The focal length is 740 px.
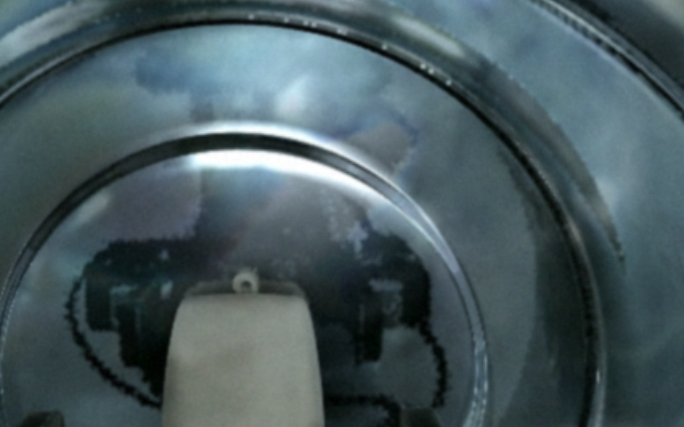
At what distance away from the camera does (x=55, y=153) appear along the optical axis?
0.181 meters

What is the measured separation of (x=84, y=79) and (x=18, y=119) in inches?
0.76

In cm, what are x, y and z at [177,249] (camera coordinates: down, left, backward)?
(0.9, 4.2, -18.5)

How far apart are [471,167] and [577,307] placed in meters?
0.047

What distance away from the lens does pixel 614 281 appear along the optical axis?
7.36 inches

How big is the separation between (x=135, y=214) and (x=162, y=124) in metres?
0.023

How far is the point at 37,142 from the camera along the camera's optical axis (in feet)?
0.592

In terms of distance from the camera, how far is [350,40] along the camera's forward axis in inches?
7.14

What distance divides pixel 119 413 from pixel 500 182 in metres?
0.116

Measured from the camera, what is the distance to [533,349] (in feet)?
0.653

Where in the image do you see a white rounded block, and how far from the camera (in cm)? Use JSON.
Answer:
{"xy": [241, 402], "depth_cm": 15.8}

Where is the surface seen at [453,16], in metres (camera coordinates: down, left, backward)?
(-0.035, -0.020, -0.133)

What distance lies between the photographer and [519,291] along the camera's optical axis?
0.643 ft

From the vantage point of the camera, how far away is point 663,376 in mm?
172

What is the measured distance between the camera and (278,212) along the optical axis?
185 millimetres
